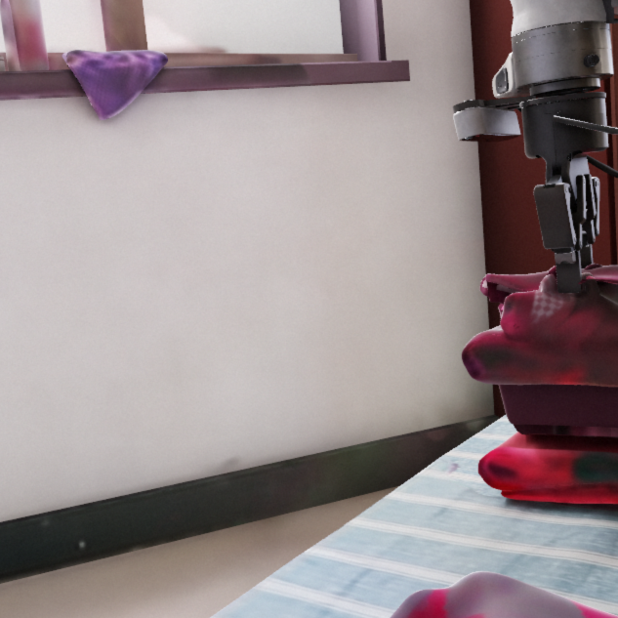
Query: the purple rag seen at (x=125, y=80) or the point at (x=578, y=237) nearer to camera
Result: point at (x=578, y=237)
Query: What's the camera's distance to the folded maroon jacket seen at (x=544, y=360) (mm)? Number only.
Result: 809
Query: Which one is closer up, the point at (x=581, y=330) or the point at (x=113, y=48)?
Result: point at (x=581, y=330)
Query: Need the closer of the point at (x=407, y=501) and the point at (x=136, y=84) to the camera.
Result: point at (x=407, y=501)
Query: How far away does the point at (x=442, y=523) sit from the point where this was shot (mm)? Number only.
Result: 885
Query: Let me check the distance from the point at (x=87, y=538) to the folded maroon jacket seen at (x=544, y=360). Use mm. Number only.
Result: 1435
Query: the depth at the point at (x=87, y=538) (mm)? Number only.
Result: 1979
